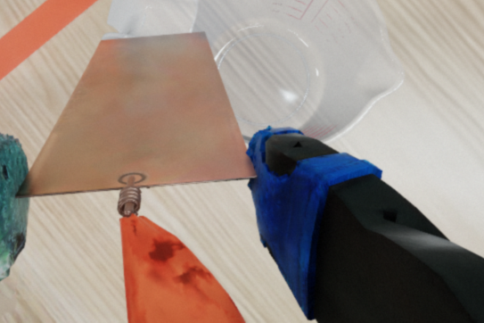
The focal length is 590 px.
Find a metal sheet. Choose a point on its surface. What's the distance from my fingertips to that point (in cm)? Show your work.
Where the fingertips would meet: at (140, 133), depth: about 12.3 cm
Metal sheet: at (120, 99), depth: about 16.2 cm
Forward = object depth - fingertip depth = 16.2 - 12.3 = 3.9 cm
Right of the fingertips: about -0.8 cm
Down from the fingertips: about -0.9 cm
Distance = sqrt(forward^2 + right^2 + down^2) = sqrt(3.9^2 + (-0.8)^2 + (-0.9)^2) = 4.1 cm
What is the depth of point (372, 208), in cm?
8.3
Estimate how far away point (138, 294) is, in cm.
8.3
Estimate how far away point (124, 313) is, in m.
0.35
